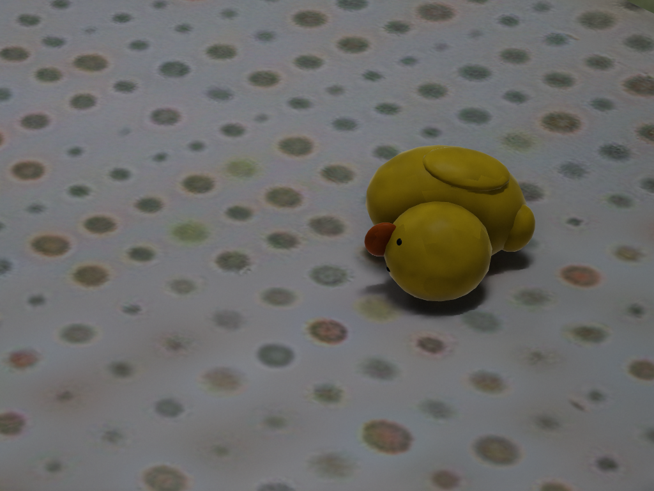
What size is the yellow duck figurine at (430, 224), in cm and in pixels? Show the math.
Real span ≈ 3.5 cm
Endpoints: (386, 262), (502, 163)
Span in the image = √((502 − 386)² + (262 − 163)²) = 153 px
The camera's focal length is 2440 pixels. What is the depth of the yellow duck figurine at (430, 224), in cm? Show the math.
Depth = focal length × real span / span in the image = 2440 × 3.5 / 153 = 55.8 cm
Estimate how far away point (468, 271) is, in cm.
54.3
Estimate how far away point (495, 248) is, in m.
0.560
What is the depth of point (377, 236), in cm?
54.6
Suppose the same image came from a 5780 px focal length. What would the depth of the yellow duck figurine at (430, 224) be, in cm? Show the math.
Depth = focal length × real span / span in the image = 5780 × 3.5 / 153 = 132.2 cm
